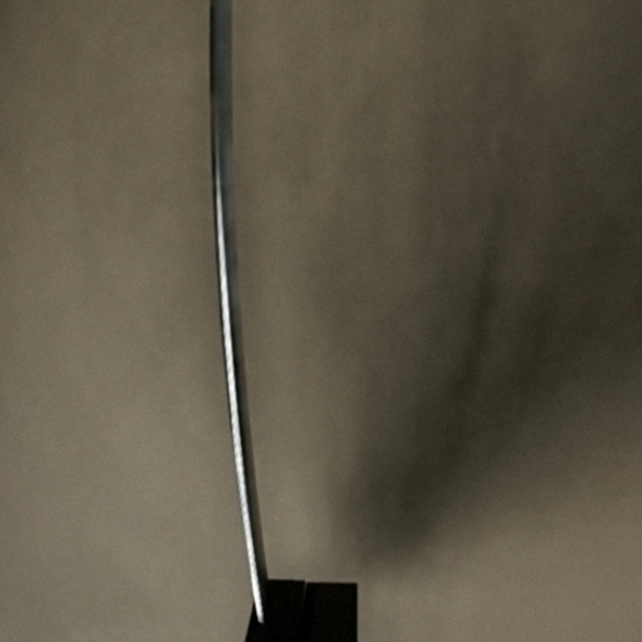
pixel [70, 116] / the silver whisk @ [222, 152] distance	5.1 centimetres
pixel [49, 344] depth estimate	8.4 centimetres
the silver whisk @ [222, 152] distance from lens	4.2 centimetres
